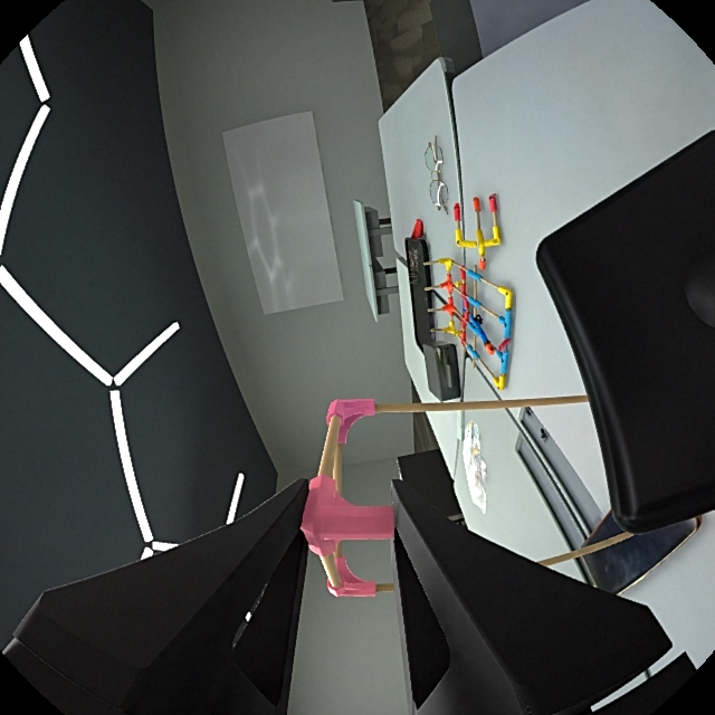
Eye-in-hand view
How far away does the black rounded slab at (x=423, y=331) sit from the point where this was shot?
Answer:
0.905 m
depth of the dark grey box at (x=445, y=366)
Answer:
0.671 m
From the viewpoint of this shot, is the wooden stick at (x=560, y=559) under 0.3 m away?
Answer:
yes
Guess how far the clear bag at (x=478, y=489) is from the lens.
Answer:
0.608 m
